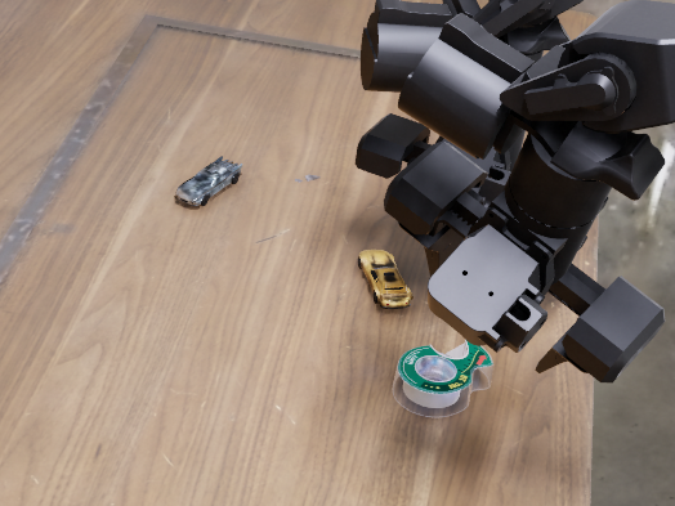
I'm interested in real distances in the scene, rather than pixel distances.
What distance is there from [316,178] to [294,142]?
0.223 ft

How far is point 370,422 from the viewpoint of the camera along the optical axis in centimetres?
102.0

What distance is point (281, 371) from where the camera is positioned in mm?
1058

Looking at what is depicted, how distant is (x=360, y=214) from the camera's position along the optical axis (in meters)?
1.256

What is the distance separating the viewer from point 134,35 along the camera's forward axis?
1500 millimetres

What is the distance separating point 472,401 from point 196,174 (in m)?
0.347

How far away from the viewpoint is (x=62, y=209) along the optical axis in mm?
1210

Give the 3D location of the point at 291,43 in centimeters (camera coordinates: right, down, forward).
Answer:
(-4.8, -22.2, 152.5)

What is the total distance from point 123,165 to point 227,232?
13.7 centimetres

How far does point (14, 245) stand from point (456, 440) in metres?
0.396

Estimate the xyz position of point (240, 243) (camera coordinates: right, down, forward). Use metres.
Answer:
(-0.081, -0.007, 1.196)

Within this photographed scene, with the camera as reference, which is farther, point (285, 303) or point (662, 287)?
point (662, 287)

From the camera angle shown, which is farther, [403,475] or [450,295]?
[403,475]

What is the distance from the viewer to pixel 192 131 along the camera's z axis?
1.346 meters

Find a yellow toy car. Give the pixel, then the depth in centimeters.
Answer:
[381,282], 114.0 centimeters

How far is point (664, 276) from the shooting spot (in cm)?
185.3

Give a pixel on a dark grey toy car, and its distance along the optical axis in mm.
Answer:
(211, 179), 1248 mm

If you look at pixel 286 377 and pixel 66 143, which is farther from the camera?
pixel 66 143

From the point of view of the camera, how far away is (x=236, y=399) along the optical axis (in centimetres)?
102.5

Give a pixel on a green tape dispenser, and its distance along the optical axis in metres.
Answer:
(442, 394), 1.022 metres
